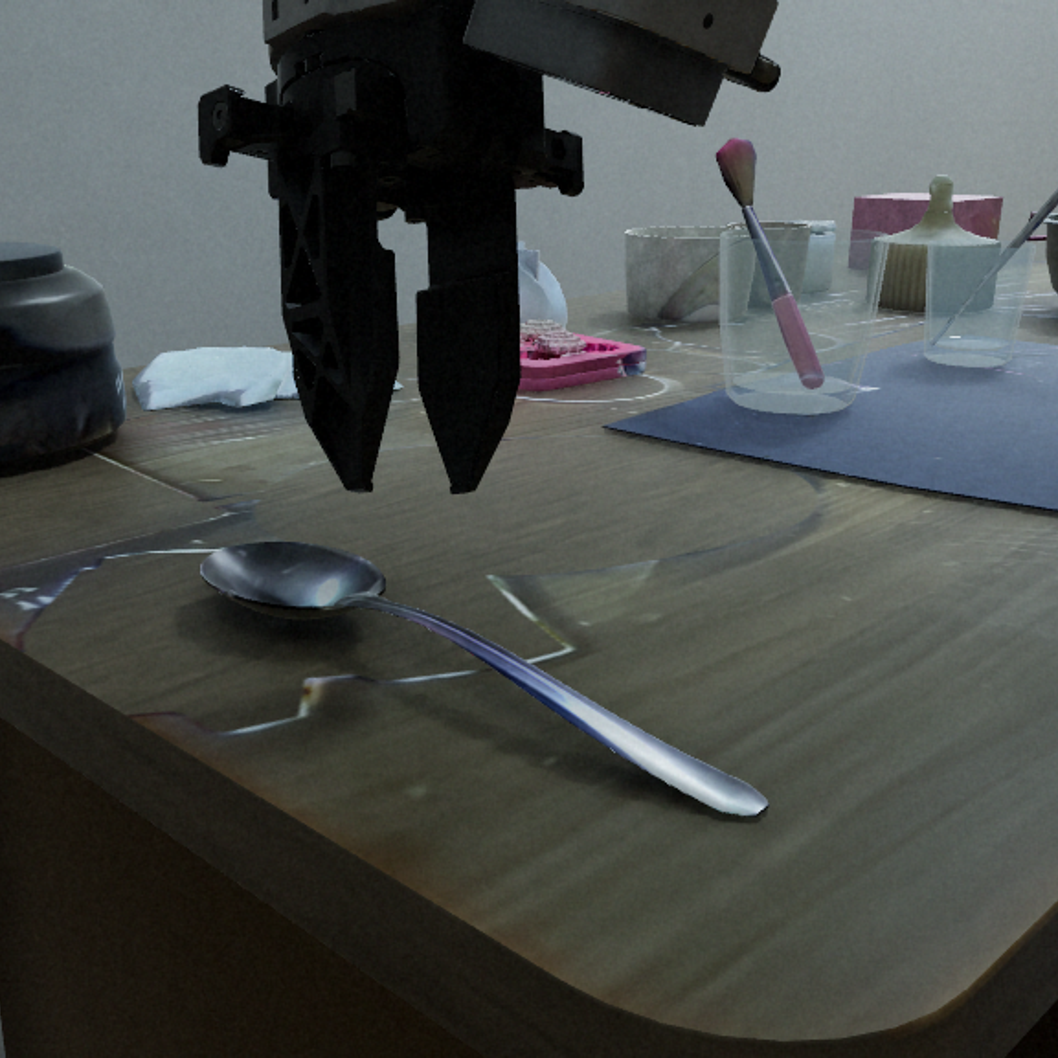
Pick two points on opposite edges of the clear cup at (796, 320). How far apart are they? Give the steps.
Physical size ≈ 6.6 cm
Edges: (720, 320), (876, 320)
Size in pixels = 876 - 720 = 156 px
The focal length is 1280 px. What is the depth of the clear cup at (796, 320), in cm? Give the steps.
Depth = focal length · physical size / size in pixels = 1280 · 6.6 / 156 = 54.2 cm
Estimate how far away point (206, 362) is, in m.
0.65
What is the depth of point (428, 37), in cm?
27.4
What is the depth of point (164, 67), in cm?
100.4
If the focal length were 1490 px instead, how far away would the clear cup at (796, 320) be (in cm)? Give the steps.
Depth = focal length · physical size / size in pixels = 1490 · 6.6 / 156 = 63.0 cm
